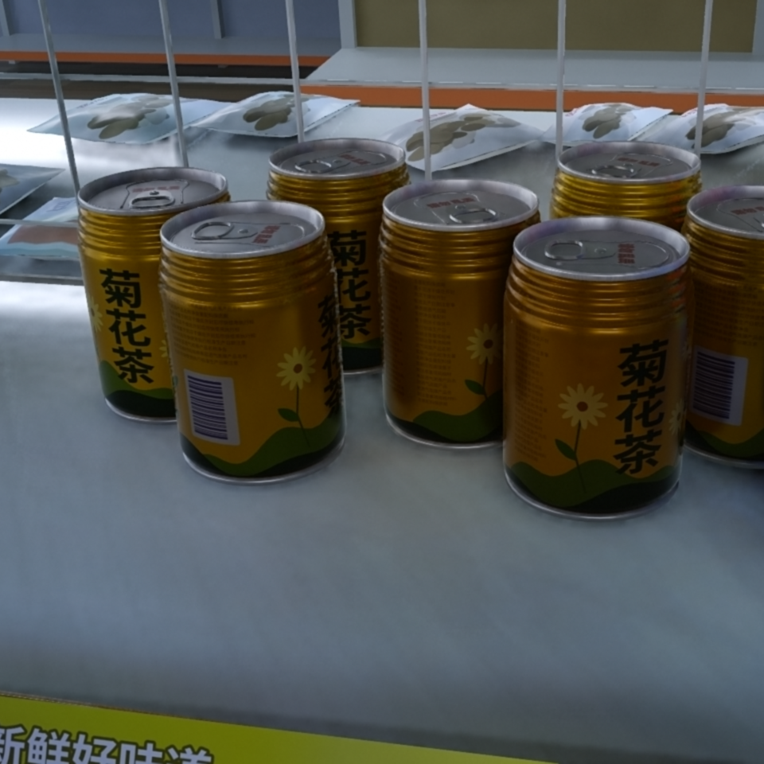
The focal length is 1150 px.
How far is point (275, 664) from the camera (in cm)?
33.3
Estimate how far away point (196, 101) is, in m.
0.84
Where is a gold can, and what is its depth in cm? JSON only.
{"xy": [250, 309], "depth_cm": 38.9}
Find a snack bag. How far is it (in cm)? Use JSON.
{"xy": [475, 140], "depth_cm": 71.6}
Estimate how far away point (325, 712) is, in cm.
31.5
